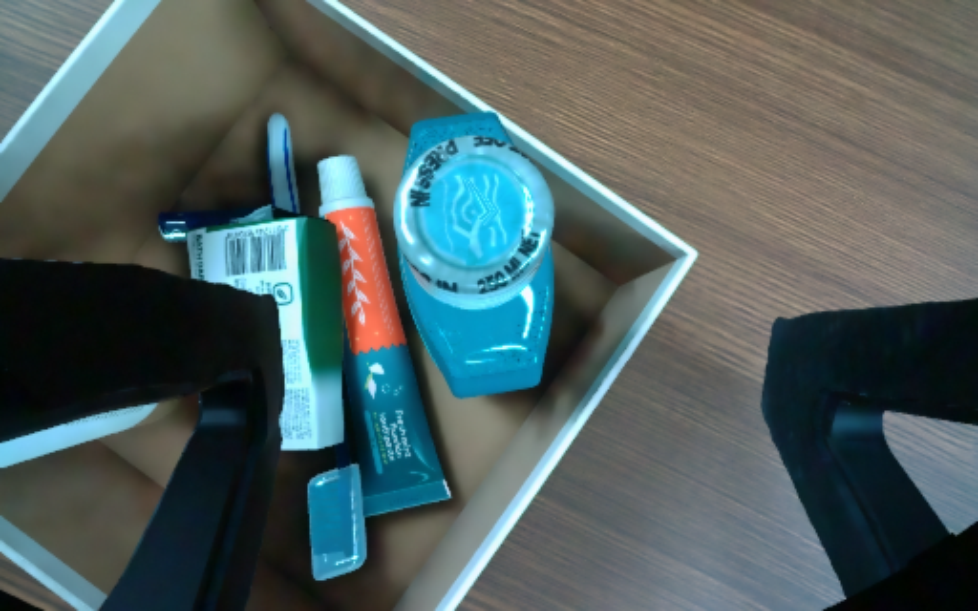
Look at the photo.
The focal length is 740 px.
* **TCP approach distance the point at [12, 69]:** 0.252 meters
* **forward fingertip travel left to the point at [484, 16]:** 0.264 meters
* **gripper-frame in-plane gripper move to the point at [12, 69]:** Left 0.214 meters; up 0.023 meters
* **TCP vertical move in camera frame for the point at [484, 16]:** Up
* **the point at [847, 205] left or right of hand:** Right
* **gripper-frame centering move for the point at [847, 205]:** Right 0.149 meters; down 0.033 meters
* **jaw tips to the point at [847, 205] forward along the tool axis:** 0.230 meters
